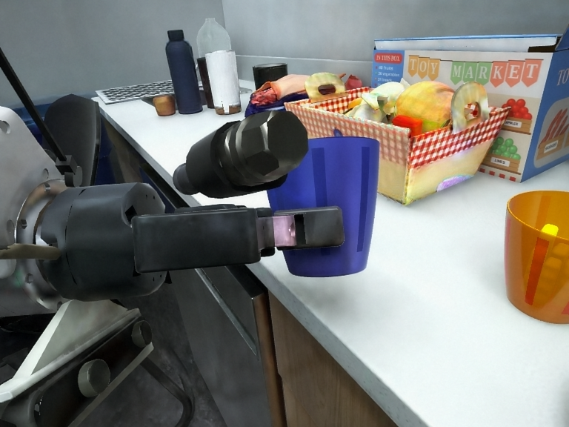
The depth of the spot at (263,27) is 138.3 centimeters.
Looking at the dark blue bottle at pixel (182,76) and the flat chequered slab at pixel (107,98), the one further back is the flat chequered slab.
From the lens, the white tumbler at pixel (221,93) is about 95.2 centimeters away.
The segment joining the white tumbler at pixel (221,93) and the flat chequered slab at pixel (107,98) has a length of 71.3 centimeters.
